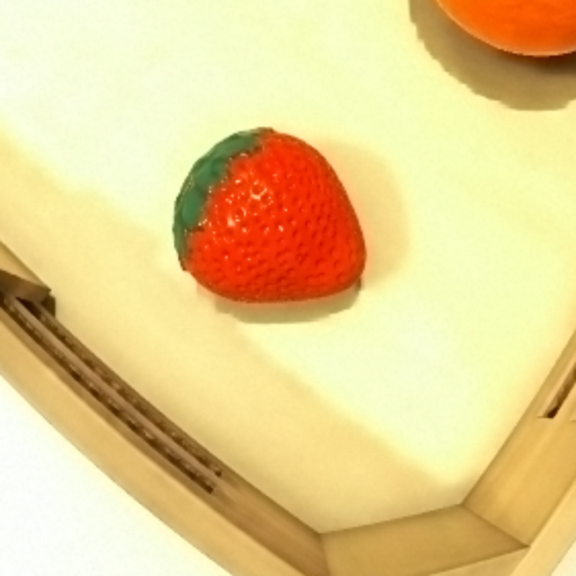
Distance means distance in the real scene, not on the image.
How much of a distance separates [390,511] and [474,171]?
0.330 ft

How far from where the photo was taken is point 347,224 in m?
0.140

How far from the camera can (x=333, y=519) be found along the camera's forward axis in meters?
0.158

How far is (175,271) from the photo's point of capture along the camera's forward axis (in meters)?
0.166

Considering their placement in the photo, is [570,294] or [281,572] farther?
[570,294]

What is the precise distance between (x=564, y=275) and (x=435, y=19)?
9.2cm

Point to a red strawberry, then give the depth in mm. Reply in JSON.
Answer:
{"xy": [296, 236], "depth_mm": 132}

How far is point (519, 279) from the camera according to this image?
0.168 meters

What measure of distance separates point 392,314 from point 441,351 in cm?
1.7

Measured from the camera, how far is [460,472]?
0.525 ft

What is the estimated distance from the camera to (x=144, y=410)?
152 mm

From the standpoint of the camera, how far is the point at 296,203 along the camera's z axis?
13.1cm

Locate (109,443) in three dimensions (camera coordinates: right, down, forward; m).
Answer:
(-0.034, 0.031, 0.112)

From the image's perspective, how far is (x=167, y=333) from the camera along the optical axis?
0.164m

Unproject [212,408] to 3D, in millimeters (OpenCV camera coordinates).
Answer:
(-20, 33, 161)

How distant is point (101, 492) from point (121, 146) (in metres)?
0.102
